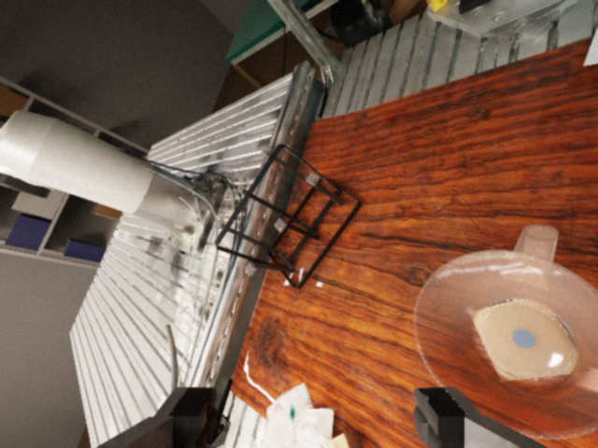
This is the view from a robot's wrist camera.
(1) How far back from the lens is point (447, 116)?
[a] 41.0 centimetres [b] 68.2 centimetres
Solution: [a]
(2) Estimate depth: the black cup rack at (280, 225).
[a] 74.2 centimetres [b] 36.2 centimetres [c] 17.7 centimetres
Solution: [b]
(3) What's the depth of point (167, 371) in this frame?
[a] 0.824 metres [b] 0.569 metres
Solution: [b]
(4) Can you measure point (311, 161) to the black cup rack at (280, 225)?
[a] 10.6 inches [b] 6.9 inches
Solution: [a]
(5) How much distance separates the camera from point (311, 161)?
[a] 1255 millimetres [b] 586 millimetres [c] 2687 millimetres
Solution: [b]
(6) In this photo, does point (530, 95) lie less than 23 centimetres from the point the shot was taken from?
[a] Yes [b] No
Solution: [b]
